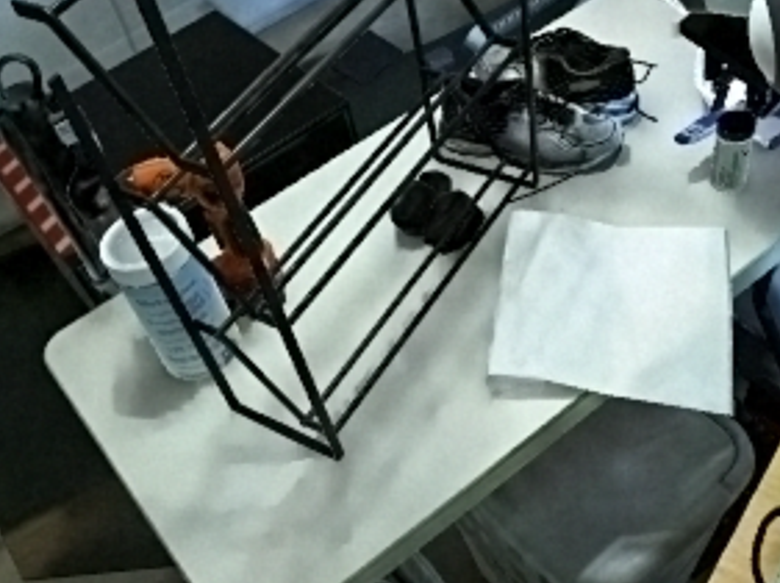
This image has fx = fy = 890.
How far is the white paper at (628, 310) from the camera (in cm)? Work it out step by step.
True span ~ 29.4 cm
Endpoints: (497, 296), (732, 322)
Span in the image = sqrt((732 - 497)**2 + (322 - 296)**2) = 236 px
Distance = focal length * true span / span in the image = 890 * 29.4 / 236 = 110.9 cm
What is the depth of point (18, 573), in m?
2.06
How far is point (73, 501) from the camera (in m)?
2.15
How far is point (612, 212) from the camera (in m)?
1.25
